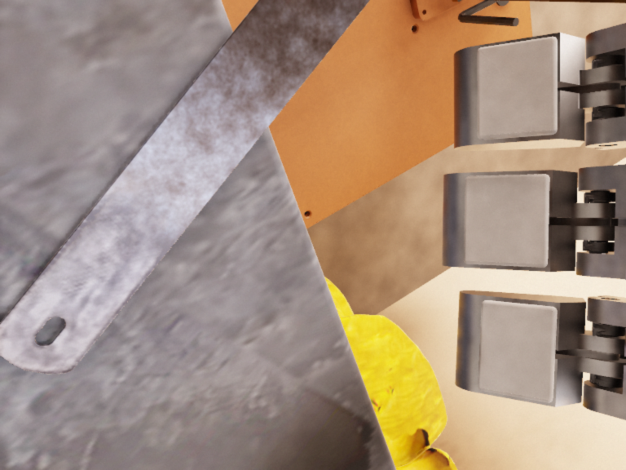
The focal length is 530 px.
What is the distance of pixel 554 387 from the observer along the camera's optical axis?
14.5 cm

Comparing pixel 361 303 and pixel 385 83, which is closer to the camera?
pixel 385 83

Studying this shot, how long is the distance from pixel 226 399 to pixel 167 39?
0.434 ft

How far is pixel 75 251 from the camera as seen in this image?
0.156 metres

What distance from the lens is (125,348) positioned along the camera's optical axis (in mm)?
178

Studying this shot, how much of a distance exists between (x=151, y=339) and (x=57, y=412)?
0.124 feet

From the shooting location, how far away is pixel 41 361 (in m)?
0.164

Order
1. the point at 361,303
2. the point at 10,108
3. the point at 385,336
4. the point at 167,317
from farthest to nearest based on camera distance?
the point at 361,303
the point at 385,336
the point at 167,317
the point at 10,108

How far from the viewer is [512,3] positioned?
793 mm

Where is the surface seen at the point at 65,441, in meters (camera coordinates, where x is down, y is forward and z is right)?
(0.071, 0.181, -0.085)

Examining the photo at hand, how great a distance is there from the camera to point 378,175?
803 mm

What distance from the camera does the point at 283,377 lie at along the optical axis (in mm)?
215

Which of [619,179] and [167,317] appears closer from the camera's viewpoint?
[619,179]

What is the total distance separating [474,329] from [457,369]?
0.58 inches

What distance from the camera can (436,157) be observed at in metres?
1.259

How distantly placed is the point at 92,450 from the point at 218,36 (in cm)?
14.7

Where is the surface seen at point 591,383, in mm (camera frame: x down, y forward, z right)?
(42, 151, 80)
